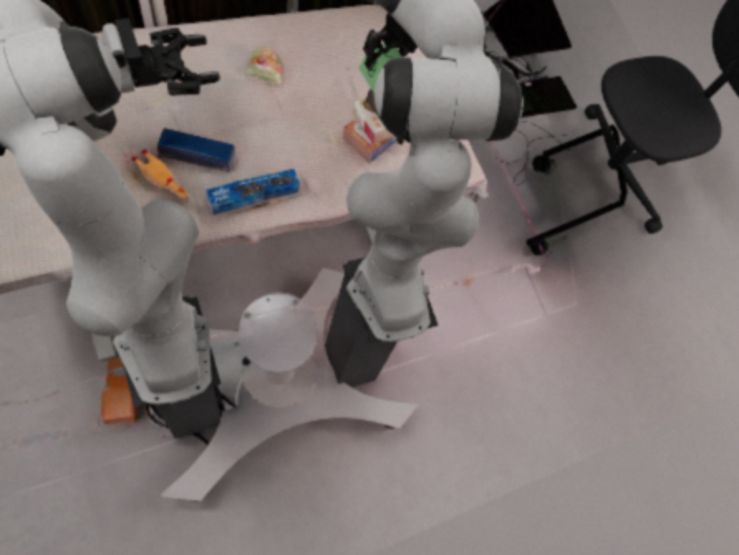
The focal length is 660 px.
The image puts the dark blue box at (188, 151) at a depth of 161 centimetres.
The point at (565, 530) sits 210 centimetres from the camera.
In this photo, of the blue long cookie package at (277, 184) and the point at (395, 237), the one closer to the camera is the point at (395, 237).
